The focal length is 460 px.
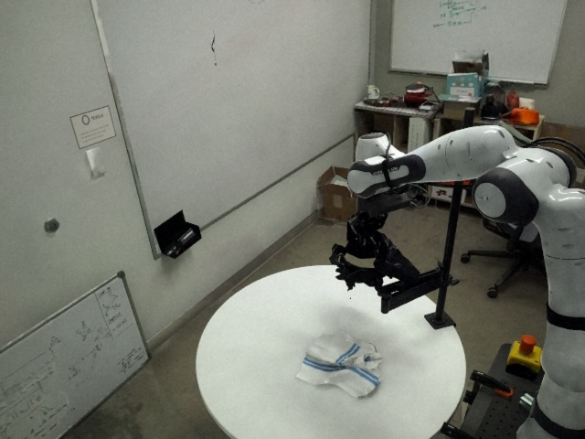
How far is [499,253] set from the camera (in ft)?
9.72

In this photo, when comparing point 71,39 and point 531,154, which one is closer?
point 531,154

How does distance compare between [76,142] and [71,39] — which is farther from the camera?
[76,142]

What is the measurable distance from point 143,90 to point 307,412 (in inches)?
60.57

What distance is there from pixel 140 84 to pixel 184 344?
1.41m

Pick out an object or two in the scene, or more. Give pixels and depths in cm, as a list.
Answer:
- black clamp [432,283]: 151.0 cm
- yellow emergency stop box [515,362]: 126.5 cm
- white towel [357,366]: 140.2 cm

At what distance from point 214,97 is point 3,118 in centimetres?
105.3

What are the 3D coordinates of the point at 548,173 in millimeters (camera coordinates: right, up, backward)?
(474, 85, -848)

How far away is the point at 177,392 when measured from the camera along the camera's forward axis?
2296 mm

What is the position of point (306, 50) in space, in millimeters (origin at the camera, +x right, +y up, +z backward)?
(93, 1103, -3003)

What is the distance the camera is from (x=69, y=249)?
1.98 m

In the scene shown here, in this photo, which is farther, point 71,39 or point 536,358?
point 71,39

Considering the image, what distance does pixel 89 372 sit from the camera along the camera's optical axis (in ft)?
7.17

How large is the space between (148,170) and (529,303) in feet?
7.49

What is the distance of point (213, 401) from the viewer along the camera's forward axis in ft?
4.57

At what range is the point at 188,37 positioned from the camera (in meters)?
2.20

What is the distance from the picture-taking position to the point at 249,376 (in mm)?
1469

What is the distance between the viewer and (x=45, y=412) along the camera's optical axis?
203.1 centimetres
